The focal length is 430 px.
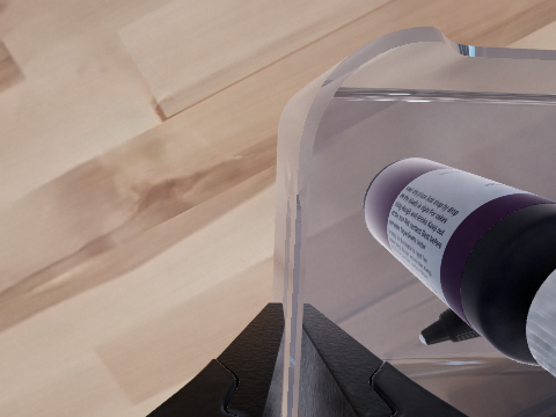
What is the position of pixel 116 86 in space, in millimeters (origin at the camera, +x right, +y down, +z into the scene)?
(-76, -57, 200)

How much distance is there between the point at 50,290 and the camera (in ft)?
0.728

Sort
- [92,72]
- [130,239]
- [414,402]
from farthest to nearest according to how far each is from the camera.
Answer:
[130,239]
[92,72]
[414,402]

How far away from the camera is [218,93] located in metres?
0.207

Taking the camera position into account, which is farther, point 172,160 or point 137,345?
point 137,345

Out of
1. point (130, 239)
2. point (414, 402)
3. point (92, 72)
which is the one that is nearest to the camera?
point (414, 402)

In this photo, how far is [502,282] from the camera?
8.6 centimetres

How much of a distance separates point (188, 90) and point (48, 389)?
18.1cm

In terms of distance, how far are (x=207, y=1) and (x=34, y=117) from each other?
0.097 m

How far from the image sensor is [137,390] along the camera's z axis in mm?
244

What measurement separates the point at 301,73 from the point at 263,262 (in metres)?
0.100

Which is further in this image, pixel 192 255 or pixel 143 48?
pixel 192 255

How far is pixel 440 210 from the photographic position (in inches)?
4.38

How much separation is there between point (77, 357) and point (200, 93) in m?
0.158

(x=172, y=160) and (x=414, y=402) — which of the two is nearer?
(x=414, y=402)

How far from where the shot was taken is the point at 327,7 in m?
0.204

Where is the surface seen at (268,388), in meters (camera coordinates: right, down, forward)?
(-0.001, 0.026, 0.062)

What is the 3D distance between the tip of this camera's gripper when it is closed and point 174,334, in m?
0.151

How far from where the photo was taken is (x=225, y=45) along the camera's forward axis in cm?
20.2

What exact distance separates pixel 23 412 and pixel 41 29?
0.204 meters

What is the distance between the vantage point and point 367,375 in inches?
2.62

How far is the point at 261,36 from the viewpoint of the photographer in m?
0.203

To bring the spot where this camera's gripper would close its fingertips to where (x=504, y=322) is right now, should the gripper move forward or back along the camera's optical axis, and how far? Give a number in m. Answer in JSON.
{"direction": "back", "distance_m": 0.018}

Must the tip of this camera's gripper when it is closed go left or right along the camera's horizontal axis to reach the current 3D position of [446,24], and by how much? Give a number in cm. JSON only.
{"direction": "right", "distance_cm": 8.0}

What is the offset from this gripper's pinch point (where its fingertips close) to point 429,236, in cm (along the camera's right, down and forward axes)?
(3.6, -2.2, 0.5)

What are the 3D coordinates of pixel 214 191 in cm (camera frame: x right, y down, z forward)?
(-3.3, -0.9, 22.0)

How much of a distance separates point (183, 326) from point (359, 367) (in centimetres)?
18.5
